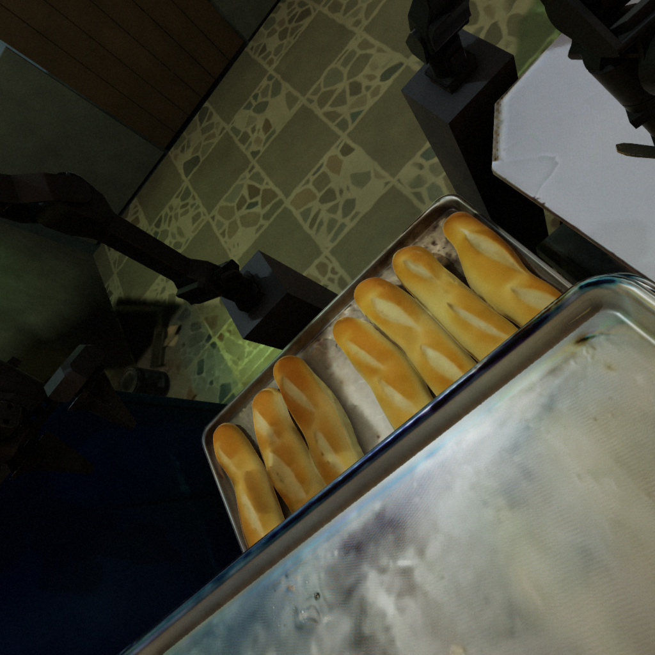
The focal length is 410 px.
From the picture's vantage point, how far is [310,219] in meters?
2.055

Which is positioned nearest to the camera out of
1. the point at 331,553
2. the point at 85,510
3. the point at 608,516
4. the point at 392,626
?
the point at 608,516

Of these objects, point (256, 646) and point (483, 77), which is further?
point (483, 77)

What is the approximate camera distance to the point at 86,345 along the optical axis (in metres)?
0.443

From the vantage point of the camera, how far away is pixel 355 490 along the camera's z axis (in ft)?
1.107

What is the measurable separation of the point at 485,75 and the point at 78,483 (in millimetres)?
965

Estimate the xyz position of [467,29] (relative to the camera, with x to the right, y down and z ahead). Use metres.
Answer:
(0.620, -1.318, 1.802)

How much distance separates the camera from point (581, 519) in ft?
0.842

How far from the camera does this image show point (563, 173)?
587mm

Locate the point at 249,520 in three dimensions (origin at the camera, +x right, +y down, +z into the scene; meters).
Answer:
(-0.129, 0.319, 0.674)

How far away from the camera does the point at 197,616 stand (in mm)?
391

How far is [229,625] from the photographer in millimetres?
377

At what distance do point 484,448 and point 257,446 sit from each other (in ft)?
1.805

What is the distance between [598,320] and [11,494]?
0.757 m

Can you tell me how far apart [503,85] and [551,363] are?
631mm

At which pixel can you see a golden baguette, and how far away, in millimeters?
(449, 364), 560 millimeters

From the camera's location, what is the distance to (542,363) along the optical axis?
290 mm

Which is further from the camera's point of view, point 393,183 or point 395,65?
point 395,65
